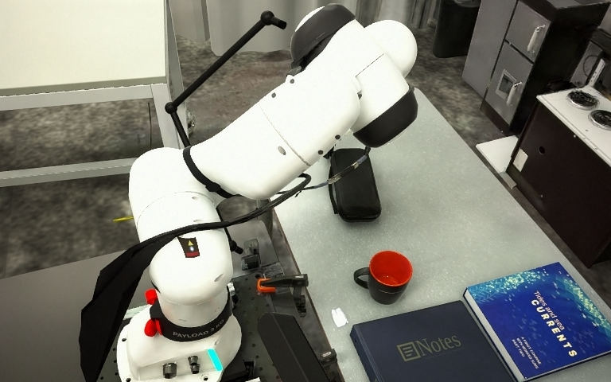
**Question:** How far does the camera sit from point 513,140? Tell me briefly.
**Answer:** 104.8 inches from the camera.

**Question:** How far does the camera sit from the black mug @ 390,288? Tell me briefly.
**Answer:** 39.7 inches from the camera.

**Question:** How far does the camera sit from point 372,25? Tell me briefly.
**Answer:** 30.3 inches from the camera.

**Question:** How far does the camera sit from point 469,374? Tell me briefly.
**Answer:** 37.5 inches from the camera.

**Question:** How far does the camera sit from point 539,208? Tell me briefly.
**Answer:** 90.7 inches from the camera.

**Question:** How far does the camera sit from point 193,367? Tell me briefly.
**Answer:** 33.7 inches from the camera.

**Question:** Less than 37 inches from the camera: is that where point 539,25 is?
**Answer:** No

